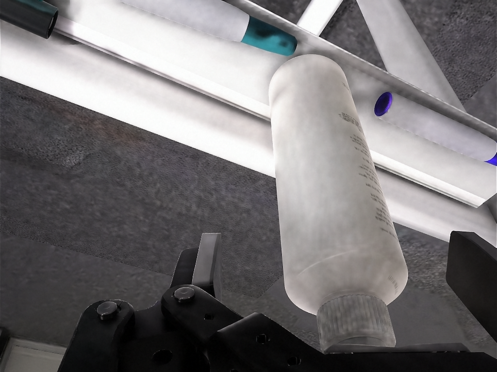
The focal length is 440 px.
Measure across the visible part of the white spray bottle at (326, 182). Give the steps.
True size ≈ 4.5 cm
Endpoints: (276, 189), (377, 175)
Size in the image = √((377 - 276)² + (189 - 175)²) = 102 px
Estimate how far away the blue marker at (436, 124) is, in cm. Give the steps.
True size ≈ 1.7 cm
Endpoints: (430, 140), (441, 114)
Size in the image = √((441 - 430)² + (140 - 114)²) = 28 px
Depth = focal length × true size / size in the image = 440 × 1.7 / 28 = 26.7 cm
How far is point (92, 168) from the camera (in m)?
1.38
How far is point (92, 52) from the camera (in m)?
0.25
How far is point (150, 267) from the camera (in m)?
1.79
